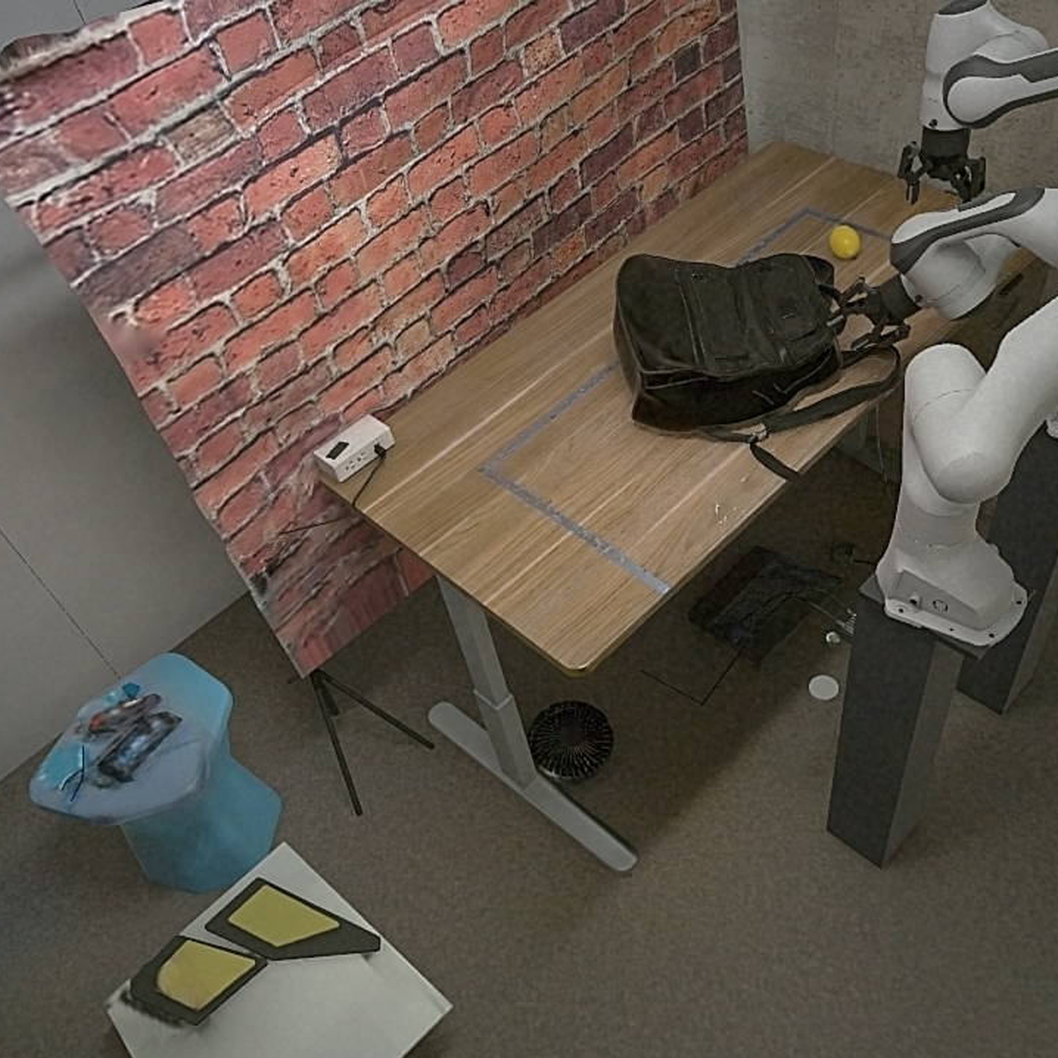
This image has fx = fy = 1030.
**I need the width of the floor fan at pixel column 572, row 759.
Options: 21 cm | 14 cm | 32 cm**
21 cm

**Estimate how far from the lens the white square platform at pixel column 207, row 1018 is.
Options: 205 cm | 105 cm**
205 cm

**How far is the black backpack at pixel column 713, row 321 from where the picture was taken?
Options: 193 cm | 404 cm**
193 cm

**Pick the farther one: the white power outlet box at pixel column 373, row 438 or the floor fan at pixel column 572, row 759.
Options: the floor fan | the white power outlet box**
the floor fan

